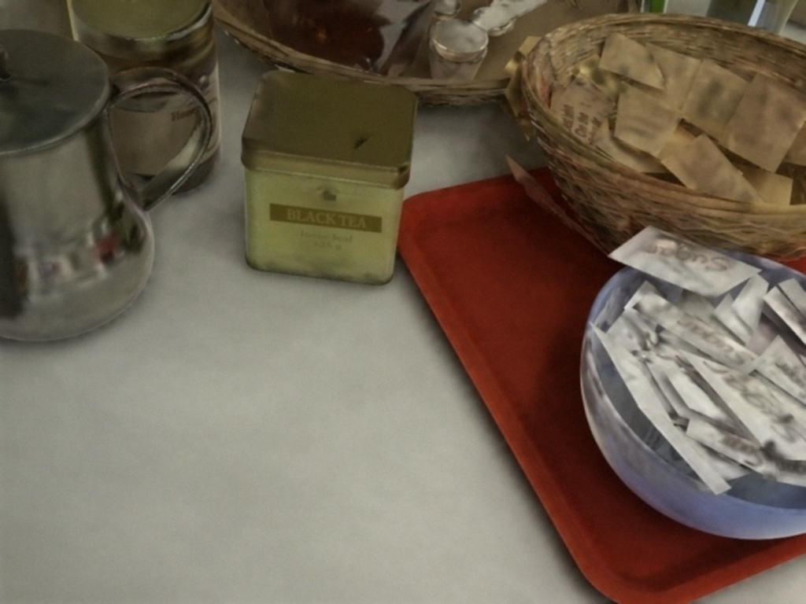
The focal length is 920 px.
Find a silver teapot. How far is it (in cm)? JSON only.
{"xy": [92, 241], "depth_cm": 44.5}
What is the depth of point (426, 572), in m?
0.41
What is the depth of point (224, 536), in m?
0.41
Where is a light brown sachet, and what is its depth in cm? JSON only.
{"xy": [770, 103], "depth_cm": 56.2}
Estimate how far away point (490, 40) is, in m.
0.69
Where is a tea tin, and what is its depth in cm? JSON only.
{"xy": [288, 228], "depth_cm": 49.4}
